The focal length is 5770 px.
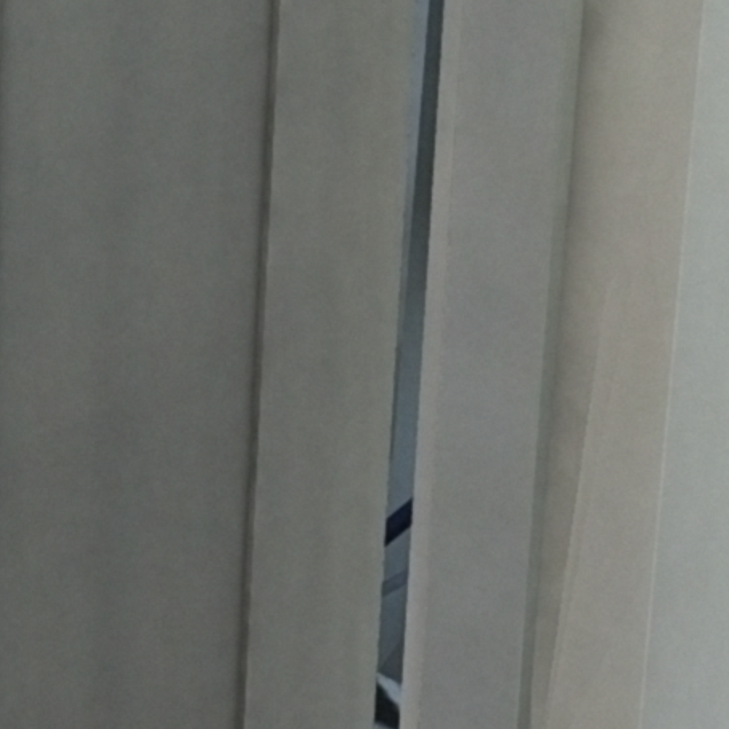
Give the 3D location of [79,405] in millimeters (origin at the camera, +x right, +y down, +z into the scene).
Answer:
(-191, 28, 3876)

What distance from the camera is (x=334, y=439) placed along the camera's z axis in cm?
400.6

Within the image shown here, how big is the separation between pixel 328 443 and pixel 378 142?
0.725ft

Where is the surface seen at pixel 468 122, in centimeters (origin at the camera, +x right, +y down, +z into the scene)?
(7.0, -16.3, 388.8)

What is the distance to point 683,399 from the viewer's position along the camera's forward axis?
367.8cm

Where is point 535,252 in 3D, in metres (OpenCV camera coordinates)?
(0.115, -0.075, 3.868)

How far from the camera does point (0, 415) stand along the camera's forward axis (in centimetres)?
384.1

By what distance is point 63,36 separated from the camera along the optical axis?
148.07 inches

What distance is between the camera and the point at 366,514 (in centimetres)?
404.7

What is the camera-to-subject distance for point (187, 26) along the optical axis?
3.816 metres

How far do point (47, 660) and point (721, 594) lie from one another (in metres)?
0.510

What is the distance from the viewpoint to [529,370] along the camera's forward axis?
3.899m

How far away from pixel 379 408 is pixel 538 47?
12.98 inches

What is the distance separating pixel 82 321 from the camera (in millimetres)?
3853

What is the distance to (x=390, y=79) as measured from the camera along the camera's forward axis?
392.1 centimetres
